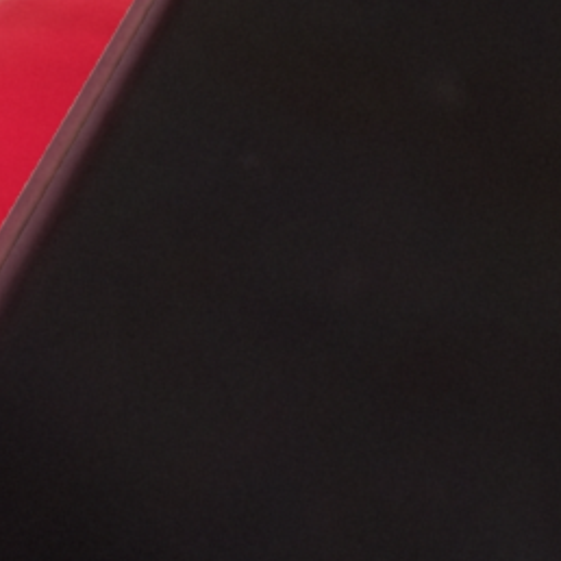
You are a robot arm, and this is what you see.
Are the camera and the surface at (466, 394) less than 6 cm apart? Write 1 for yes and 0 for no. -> 0
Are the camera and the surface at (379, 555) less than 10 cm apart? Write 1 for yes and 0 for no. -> 0
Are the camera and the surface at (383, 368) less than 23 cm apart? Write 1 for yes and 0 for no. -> 1
